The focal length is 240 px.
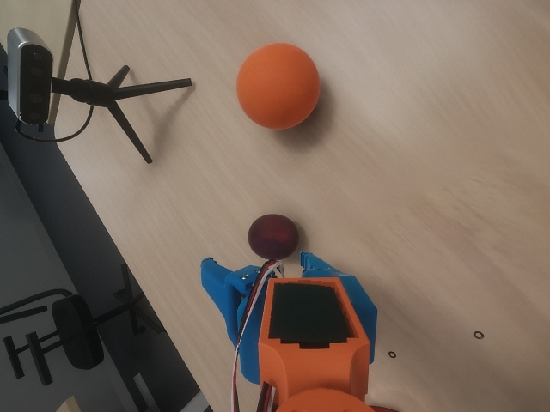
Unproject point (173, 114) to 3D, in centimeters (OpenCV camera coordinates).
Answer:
(-14.4, -13.0, 34.6)

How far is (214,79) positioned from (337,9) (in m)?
0.16

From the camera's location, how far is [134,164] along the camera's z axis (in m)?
0.42

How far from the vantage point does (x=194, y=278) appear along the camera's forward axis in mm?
382

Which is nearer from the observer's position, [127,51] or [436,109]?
[436,109]

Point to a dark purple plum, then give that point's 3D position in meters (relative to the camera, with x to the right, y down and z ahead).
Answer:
[275, 241], at (0.001, 0.035, 0.232)

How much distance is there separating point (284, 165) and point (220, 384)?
37.3 centimetres

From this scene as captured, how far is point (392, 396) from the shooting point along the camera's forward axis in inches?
9.58

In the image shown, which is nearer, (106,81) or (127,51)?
(127,51)

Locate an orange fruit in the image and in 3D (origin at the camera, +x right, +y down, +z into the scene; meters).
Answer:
[270,69], at (-0.003, -0.104, 0.181)

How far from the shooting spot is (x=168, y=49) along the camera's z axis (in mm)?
329

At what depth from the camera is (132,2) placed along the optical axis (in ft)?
1.15

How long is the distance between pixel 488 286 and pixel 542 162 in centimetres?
10.0

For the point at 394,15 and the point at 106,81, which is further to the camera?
the point at 106,81

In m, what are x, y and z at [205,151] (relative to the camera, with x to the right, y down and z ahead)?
(-0.092, -0.073, 0.325)

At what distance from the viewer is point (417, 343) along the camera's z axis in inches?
8.74

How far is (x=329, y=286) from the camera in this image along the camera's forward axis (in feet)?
0.31

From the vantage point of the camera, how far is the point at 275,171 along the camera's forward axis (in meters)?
0.27

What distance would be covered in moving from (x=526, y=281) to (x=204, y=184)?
0.34m
